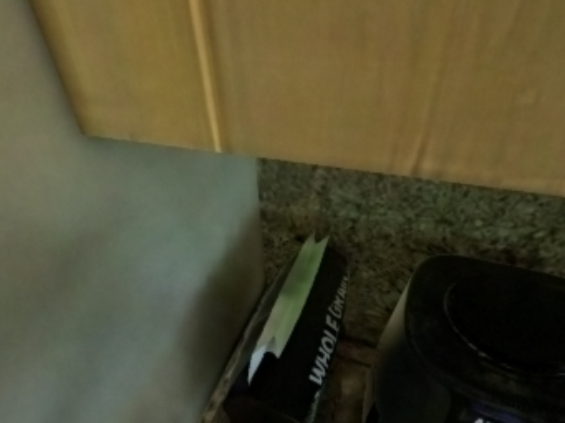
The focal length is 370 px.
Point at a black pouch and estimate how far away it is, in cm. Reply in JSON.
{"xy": [302, 296], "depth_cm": 48.1}
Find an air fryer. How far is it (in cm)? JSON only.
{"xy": [481, 410], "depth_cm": 37.1}
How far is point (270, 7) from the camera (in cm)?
17.5
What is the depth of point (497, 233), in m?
0.52
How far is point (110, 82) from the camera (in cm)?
23.7
